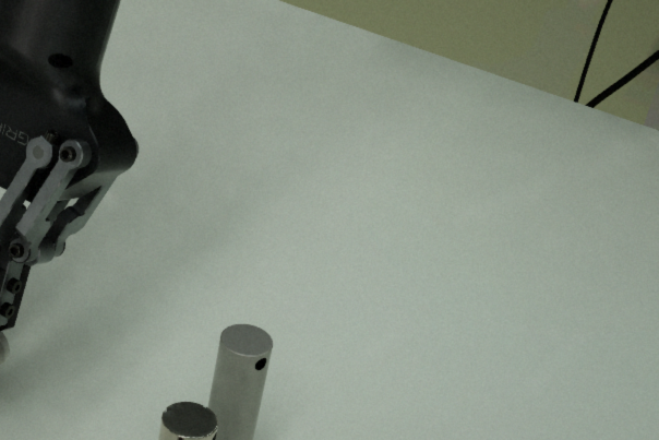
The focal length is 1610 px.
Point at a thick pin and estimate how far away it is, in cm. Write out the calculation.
Position in the image: (235, 384)
Edges: (208, 404), (259, 411)
Apparent size = sqrt((259 - 208)^2 + (411 - 404)^2) = 51 px
Physical size: about 1.9 cm
Distance = focal length * physical size / apparent size = 1610 * 1.9 / 51 = 60.0 cm
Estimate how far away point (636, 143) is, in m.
0.907
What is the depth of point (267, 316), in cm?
72.0
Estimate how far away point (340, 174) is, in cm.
83.0
